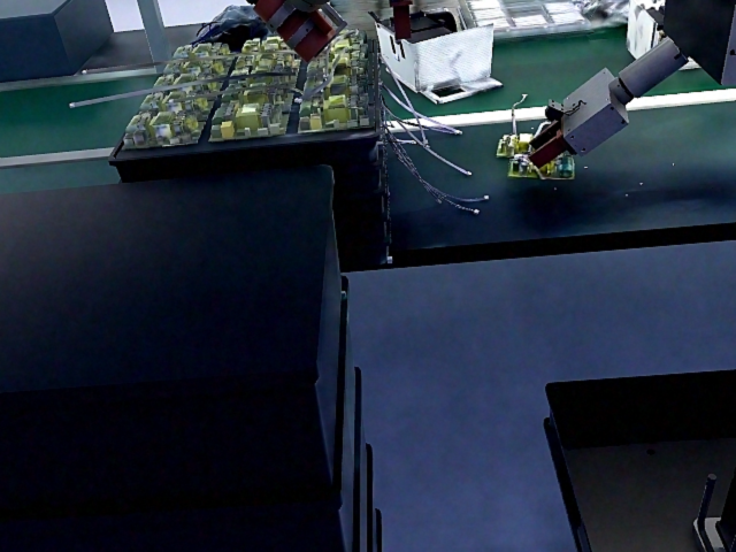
[INFO] shallower of the white housing @ x=435, y=45 and the green circuit board @ x=559, y=166: The green circuit board.
[INFO] shallower of the spot at pixel x=304, y=171 and the loose cables @ x=431, y=128: The spot at pixel x=304, y=171.
[INFO] shallower of the spot at pixel x=50, y=275 and the spot at pixel x=420, y=199: The spot at pixel x=50, y=275.
[INFO] shallower of the spot at pixel x=493, y=212 and the spot at pixel x=631, y=32: The spot at pixel x=493, y=212.
[INFO] line length the loose cables @ x=431, y=128 to the spot at pixel x=475, y=472: 77 cm.
[INFO] the spot at pixel x=475, y=472 range from camera: 166 cm.
